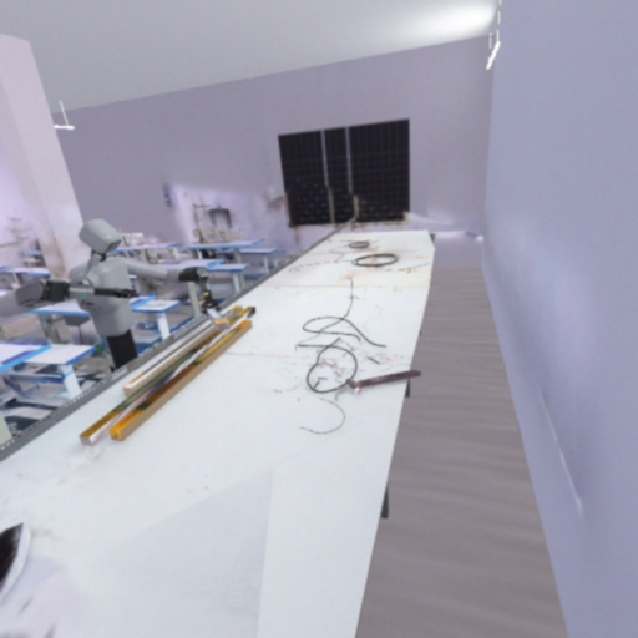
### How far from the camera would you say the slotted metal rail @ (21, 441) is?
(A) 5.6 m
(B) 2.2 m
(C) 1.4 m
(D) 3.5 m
C

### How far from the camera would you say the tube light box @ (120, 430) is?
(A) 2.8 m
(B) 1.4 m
B

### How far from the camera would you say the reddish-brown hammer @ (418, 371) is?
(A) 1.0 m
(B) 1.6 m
B

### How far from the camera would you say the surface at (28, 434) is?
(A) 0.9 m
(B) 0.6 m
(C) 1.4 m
C

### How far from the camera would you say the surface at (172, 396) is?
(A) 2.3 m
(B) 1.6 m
B

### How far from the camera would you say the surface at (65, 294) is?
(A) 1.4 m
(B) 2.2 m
A

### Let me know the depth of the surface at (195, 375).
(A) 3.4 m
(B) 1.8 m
B

